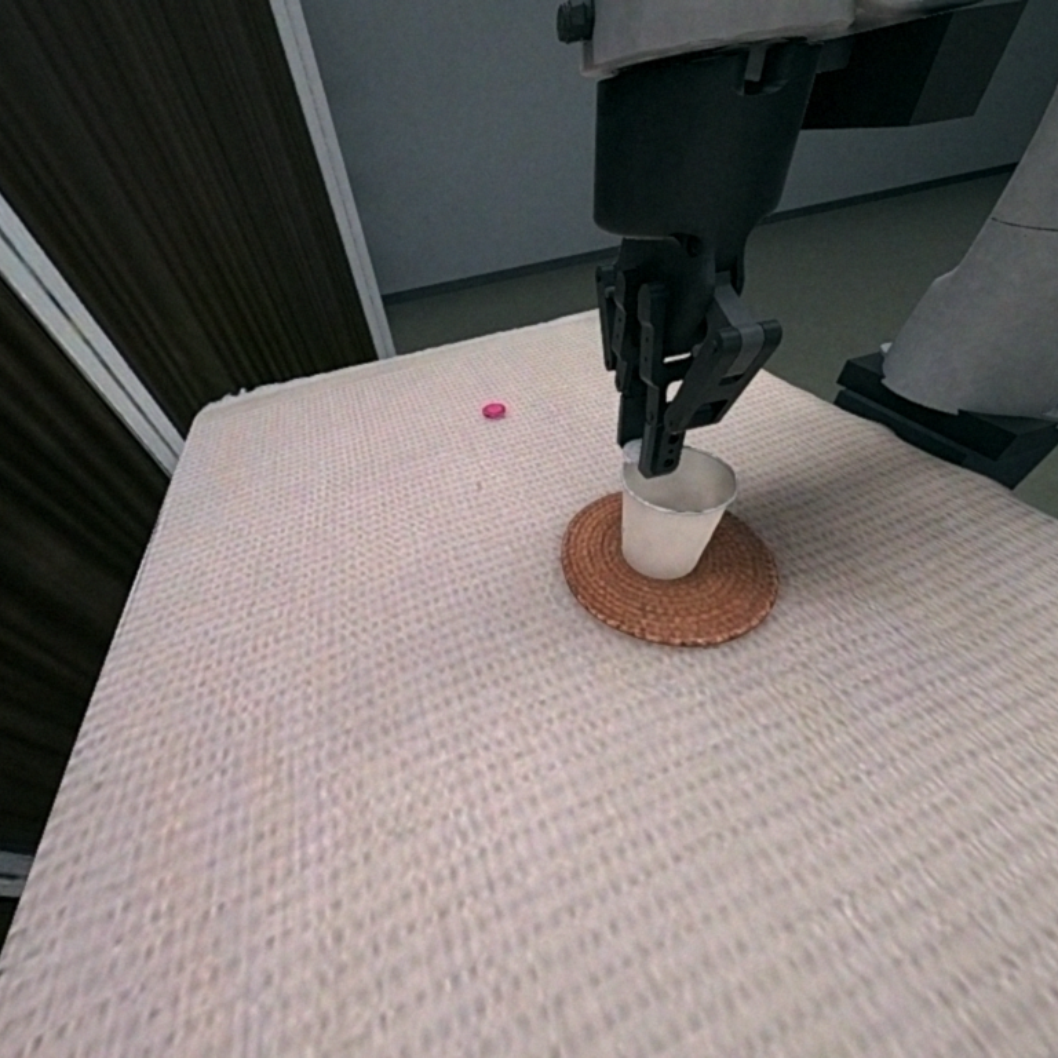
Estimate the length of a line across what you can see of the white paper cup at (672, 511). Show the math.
Physical size ≈ 6.4 cm
Endpoints: (621, 513), (723, 511)
Apparent size = sqrt((723 - 621)^2 + (513 - 511)^2) = 102 px
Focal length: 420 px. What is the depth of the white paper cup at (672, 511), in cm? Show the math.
Distance = focal length * physical size / apparent size = 420 * 6.4 / 102 = 26.4 cm
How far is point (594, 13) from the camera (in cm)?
13.5
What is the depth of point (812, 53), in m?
0.132
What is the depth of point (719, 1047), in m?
0.161
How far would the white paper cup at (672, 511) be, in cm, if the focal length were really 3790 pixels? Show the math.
Distance = focal length * physical size / apparent size = 3790 * 6.4 / 102 = 237.8 cm
